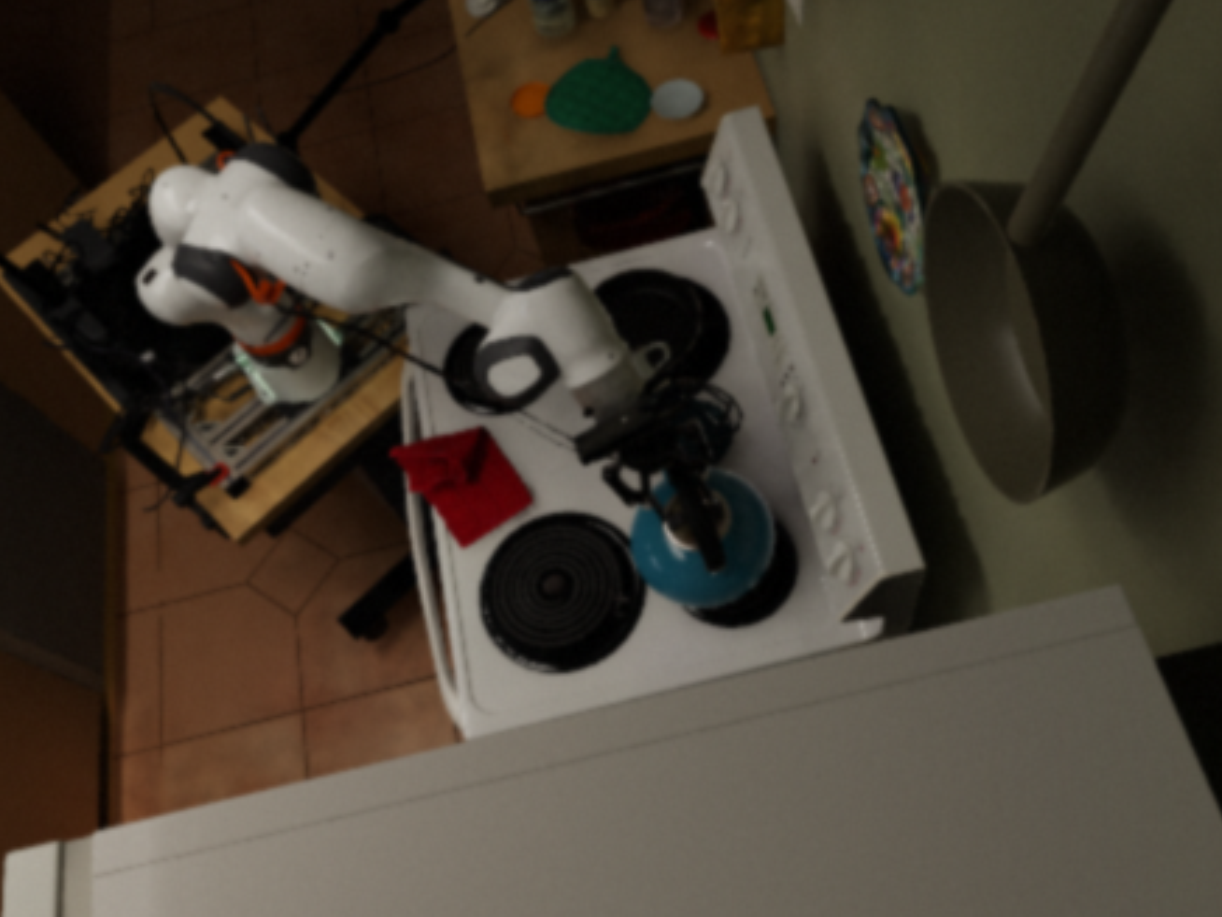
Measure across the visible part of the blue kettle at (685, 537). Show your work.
Physical size ≈ 19.7 cm
Opposite edges: (630, 537), (773, 537)
Apparent size = 773 - 630 = 143 px
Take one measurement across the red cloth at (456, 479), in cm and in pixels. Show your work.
Physical size ≈ 13.4 cm
Opposite edges: (429, 498), (501, 450)
Apparent size = √((501 - 429)² + (498 - 450)²) = 87 px
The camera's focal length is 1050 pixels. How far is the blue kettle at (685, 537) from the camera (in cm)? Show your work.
Depth = focal length · physical size / apparent size = 1050 · 19.7 / 143 = 144.7 cm
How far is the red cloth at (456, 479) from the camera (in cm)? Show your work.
Depth = focal length · physical size / apparent size = 1050 · 13.4 / 87 = 161.7 cm
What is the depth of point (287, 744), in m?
2.46
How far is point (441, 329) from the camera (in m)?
1.77
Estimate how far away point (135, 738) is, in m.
2.51
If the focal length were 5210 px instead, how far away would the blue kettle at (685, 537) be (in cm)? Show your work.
Depth = focal length · physical size / apparent size = 5210 · 19.7 / 143 = 717.7 cm
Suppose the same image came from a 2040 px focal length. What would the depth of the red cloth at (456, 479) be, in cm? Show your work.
Depth = focal length · physical size / apparent size = 2040 · 13.4 / 87 = 314.2 cm
